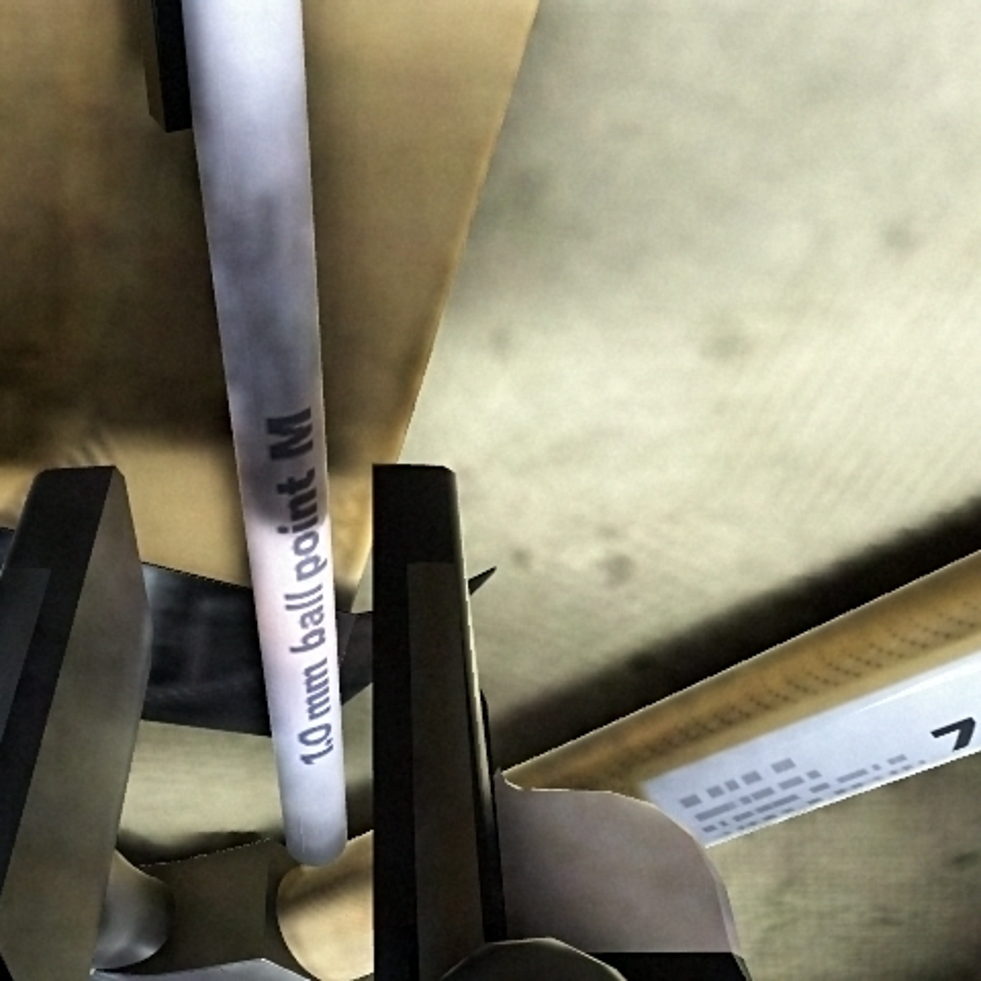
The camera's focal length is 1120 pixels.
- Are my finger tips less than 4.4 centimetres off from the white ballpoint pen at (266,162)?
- Yes
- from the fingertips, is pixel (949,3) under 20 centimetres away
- Yes
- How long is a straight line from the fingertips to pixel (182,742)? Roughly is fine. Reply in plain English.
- Pixel (182,742) lies roughly 9 centimetres from the fingertips.
